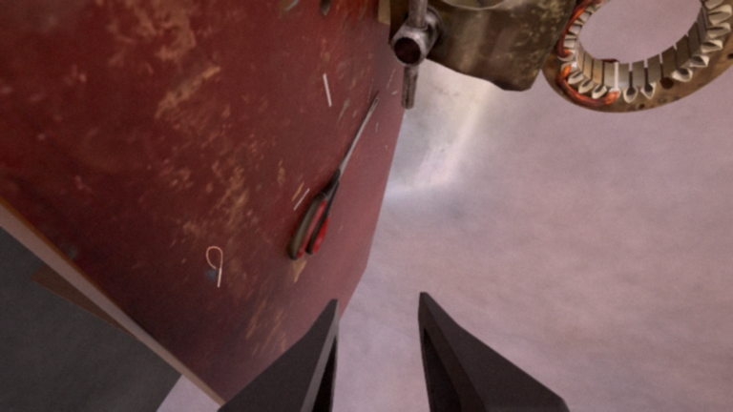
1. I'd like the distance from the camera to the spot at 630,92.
Maybe 34.2 centimetres.
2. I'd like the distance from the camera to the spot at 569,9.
Maybe 27.4 centimetres.
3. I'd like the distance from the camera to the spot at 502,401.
Maybe 8.1 centimetres.
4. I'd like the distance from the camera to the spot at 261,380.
Maybe 9.4 centimetres.
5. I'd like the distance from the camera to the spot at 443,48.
Maybe 30.0 centimetres.
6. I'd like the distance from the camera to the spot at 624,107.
Maybe 34.6 centimetres.
